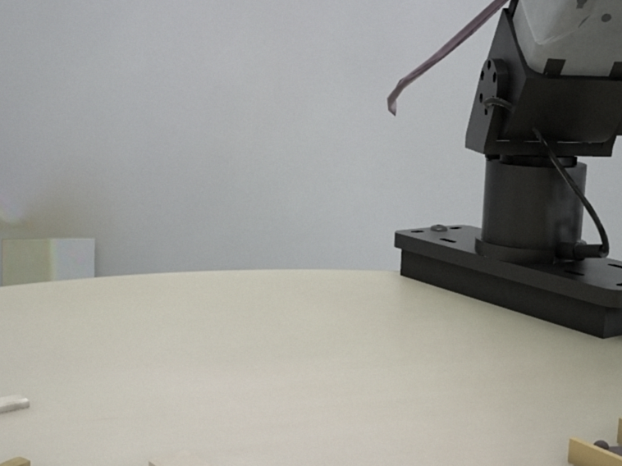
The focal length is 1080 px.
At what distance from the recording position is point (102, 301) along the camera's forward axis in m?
0.643

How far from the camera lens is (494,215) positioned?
0.657 metres

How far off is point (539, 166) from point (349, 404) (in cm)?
23.8

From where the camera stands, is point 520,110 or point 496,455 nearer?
point 496,455

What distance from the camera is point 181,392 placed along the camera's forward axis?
485 mm

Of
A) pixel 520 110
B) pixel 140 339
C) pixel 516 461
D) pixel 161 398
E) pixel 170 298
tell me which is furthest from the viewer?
pixel 170 298

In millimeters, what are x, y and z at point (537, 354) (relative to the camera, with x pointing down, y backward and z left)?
(64, -559, -119)

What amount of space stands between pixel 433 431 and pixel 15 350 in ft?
0.724

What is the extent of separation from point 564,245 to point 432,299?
0.089m

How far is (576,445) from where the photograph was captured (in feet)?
1.345

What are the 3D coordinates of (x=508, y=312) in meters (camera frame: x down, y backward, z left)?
(0.048, -0.646, -0.119)

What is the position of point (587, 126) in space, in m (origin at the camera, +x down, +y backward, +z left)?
(-0.062, -0.622, -0.161)

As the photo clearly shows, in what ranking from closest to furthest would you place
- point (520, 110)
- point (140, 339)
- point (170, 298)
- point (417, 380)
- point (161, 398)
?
point (161, 398) < point (417, 380) < point (140, 339) < point (520, 110) < point (170, 298)

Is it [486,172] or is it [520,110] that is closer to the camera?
[520,110]

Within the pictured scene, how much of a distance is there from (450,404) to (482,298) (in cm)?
20.1

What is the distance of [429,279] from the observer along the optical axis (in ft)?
2.340

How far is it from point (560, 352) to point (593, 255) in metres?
0.081

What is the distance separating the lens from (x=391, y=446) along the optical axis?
1.401 feet

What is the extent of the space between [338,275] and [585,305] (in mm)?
189

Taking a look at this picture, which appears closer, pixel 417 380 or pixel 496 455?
pixel 496 455

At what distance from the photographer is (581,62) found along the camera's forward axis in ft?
1.930

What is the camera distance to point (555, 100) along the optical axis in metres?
0.604

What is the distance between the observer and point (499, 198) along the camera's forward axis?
65.3 cm
